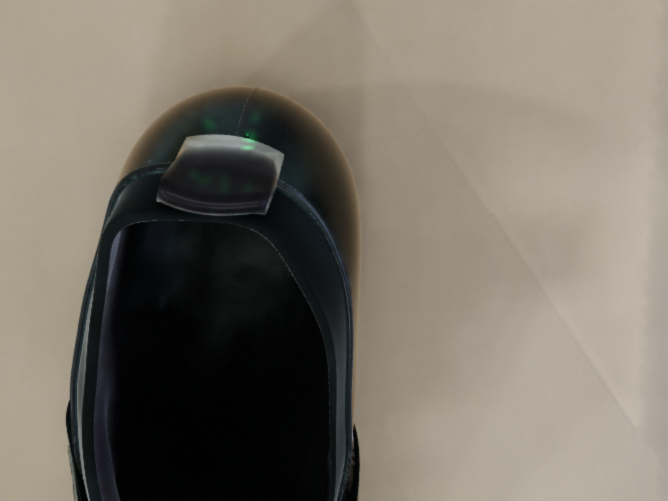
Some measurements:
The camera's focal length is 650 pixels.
<question>Please determine how far apart the surface at (x=320, y=300) and the surface at (x=296, y=119) are. Reply in plain English.</question>
<answer>I'd say 49 millimetres.</answer>
<question>Would you say the surface at (x=236, y=116) is behind the surface at (x=444, y=252), depth-wise, from the camera's view?</question>
<answer>nope</answer>
<question>Nearer to camera: the surface at (x=512, y=175), or the surface at (x=296, y=119)? Reply in plain English.</question>
<answer>the surface at (x=296, y=119)</answer>
<question>the camera and the surface at (x=58, y=83) more than 100 millimetres apart?</question>
<answer>yep</answer>
<question>how far apart the surface at (x=444, y=252) and the surface at (x=512, y=175)
Reply in plain English.</question>
<answer>My estimate is 40 millimetres.</answer>
